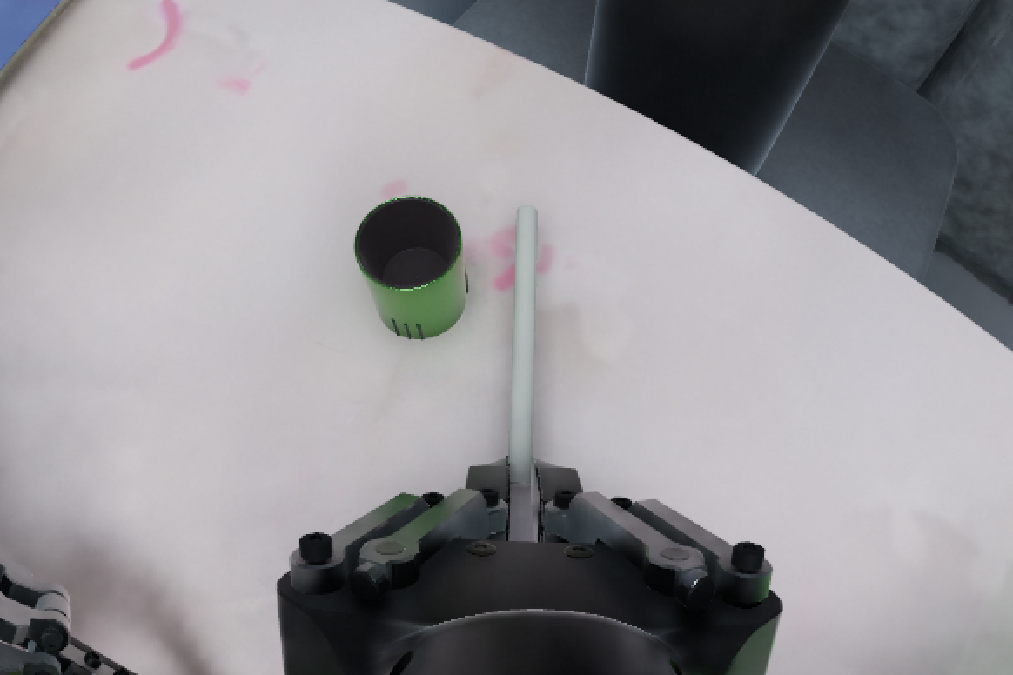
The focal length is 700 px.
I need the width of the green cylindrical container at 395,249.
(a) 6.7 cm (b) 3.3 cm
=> b
